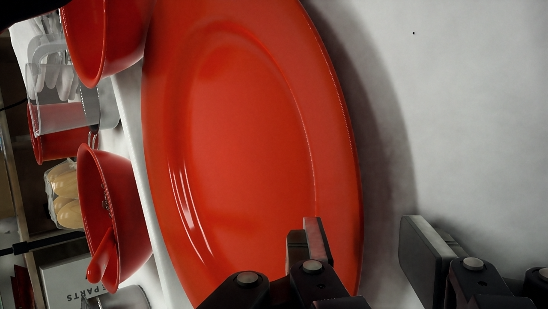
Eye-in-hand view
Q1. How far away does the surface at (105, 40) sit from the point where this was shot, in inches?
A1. 11.8 inches

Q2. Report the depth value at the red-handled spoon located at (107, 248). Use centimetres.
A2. 37.7 centimetres

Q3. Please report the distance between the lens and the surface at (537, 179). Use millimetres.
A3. 134 millimetres

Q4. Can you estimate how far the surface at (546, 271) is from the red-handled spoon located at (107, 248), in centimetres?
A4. 34.6 centimetres

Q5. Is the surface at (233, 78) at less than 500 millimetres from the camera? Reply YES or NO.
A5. YES

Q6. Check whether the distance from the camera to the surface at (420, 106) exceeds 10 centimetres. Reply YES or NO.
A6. YES

